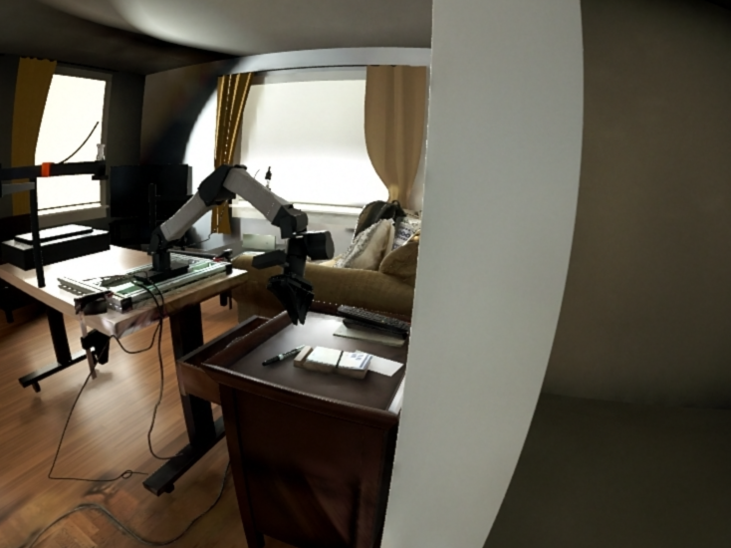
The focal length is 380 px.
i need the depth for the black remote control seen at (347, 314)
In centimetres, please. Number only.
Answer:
101.9
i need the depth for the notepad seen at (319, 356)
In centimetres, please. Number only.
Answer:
83.2
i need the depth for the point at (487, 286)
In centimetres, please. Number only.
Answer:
34.8
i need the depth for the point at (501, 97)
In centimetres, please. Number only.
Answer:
30.5
